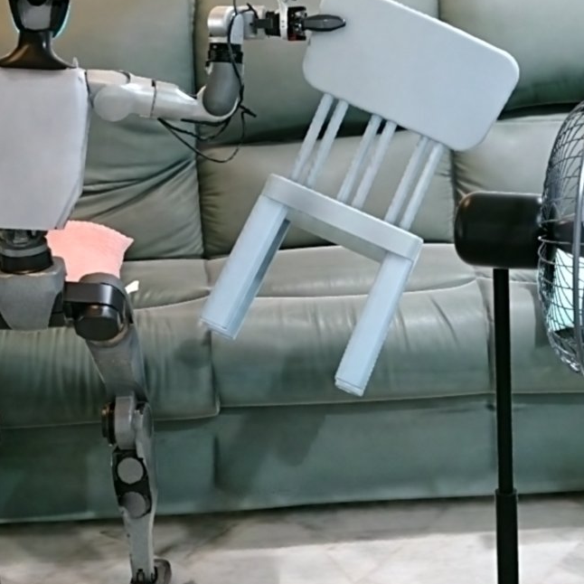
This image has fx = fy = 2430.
Operator: Can you measure the light blue chair @ (x=441, y=61) to the fan @ (x=513, y=225)? Use feet. Number only.
Robot: 3.0
Operator: am i right that the spot at (x=439, y=547) is further from camera than the fan @ (x=513, y=225)
Write 1 for yes and 0 for no.
Robot: 1
Operator: How far into the scene is the light blue chair @ (x=441, y=61), counting from the camera? Use feet. Number only.
Robot: 14.1
Operator: Give the depth of the spot at (x=177, y=486) relative to the camera. Use feet. Number only.
Robot: 16.0
Operator: Estimate, in the real 3D scene, the distance from the spot at (x=19, y=530) to the spot at (x=265, y=416). Use feet. Number only.
Robot: 1.9
Operator: Where along the depth axis is the spot at (x=122, y=412), counting from the camera? Use feet. Number only.
Robot: 14.8
Operator: If I'm looking through this camera, how far away is the spot at (x=265, y=416)? Use feet. Number only.
Robot: 15.8
